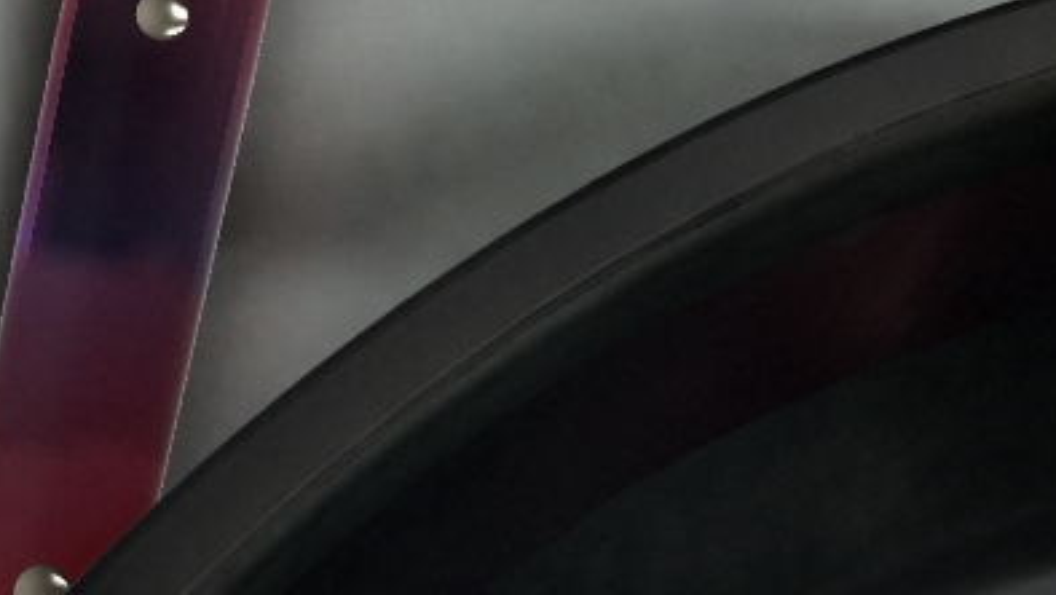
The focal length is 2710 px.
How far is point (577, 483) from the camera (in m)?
0.208
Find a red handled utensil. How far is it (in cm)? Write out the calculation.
Location: (138, 253)
Edge pixels: (21, 216), (214, 254)
Span in pixels = sqrt((214 - 21)**2 + (254 - 216)**2) = 197 px
True span ~ 1.6 cm
Distance from the camera = focal length * true span / span in pixels = 2710 * 1.6 / 197 = 22.0 cm
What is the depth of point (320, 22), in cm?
24.6
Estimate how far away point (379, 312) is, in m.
0.239
